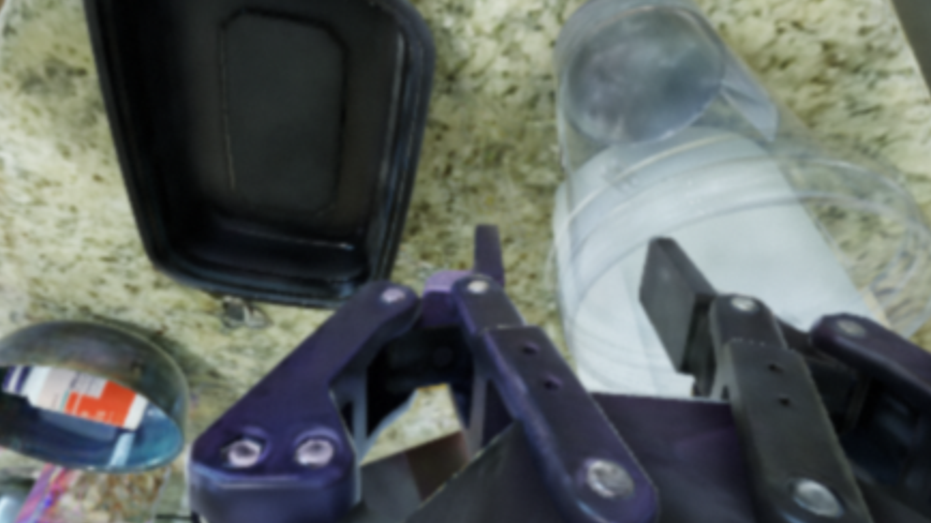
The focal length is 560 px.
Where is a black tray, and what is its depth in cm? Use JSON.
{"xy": [318, 91], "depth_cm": 30.1}
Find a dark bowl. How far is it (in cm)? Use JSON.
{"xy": [101, 354], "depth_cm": 42.4}
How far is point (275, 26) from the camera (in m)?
0.277
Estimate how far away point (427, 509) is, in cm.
7.3
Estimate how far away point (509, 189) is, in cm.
34.7
